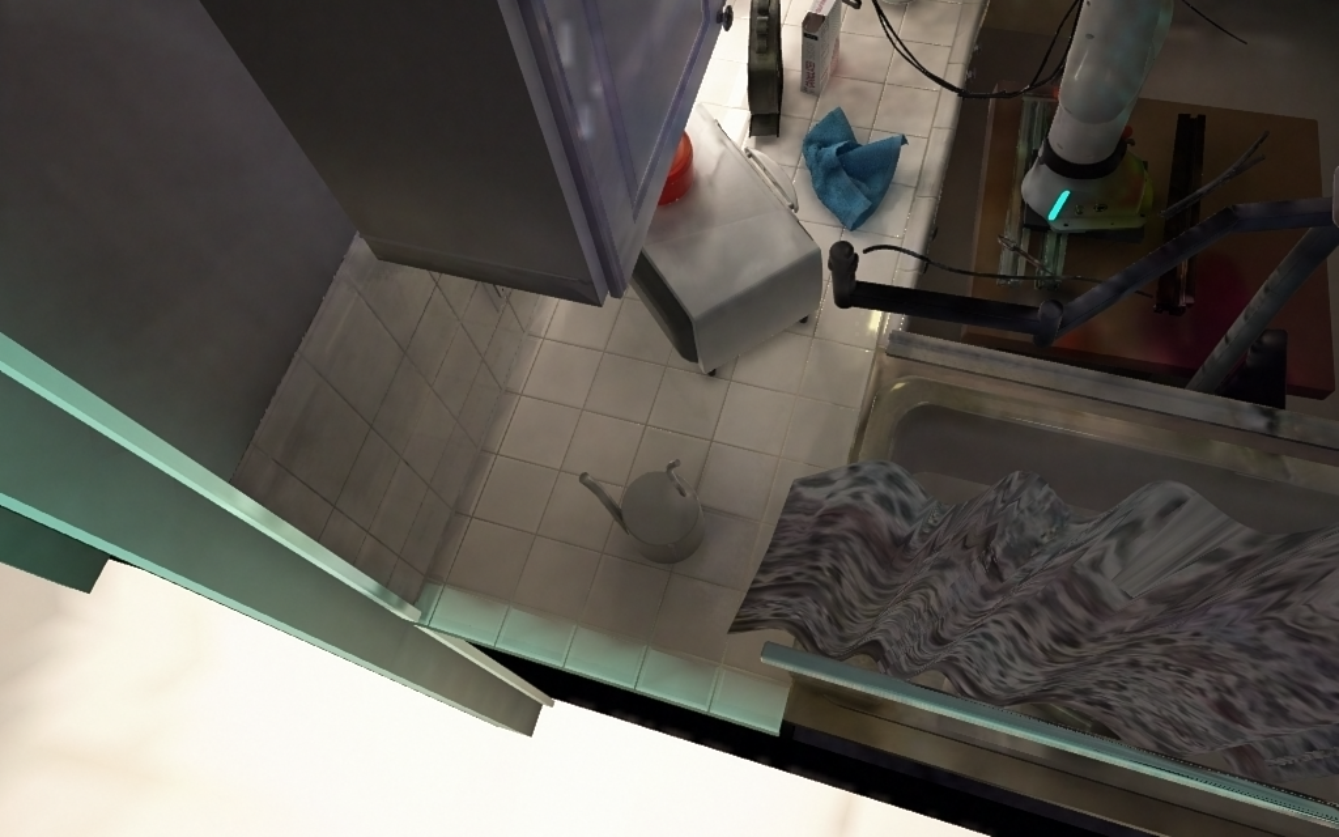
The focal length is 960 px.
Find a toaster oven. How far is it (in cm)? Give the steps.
Pixel: (722, 287)
Opposite edges: (636, 292), (792, 183)
Span in pixels = sqrt((792 - 636)**2 + (292 - 183)**2) = 190 px
Actual span ~ 29.2 cm
Depth = focal length * actual span / span in pixels = 960 * 29.2 / 190 = 147.5 cm
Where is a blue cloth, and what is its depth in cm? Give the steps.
Pixel: (849, 173)
Opposite edges: (803, 149), (888, 188)
Span in pixels = sqrt((888 - 803)**2 + (188 - 149)**2) = 94 px
Actual span ~ 16.5 cm
Depth = focal length * actual span / span in pixels = 960 * 16.5 / 94 = 168.5 cm
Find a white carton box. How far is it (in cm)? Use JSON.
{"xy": [827, 34], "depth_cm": 169.0}
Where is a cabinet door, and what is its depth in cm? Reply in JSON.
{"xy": [628, 144], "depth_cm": 98.1}
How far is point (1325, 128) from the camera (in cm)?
272.8
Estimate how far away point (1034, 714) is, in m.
1.298
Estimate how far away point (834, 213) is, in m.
1.662
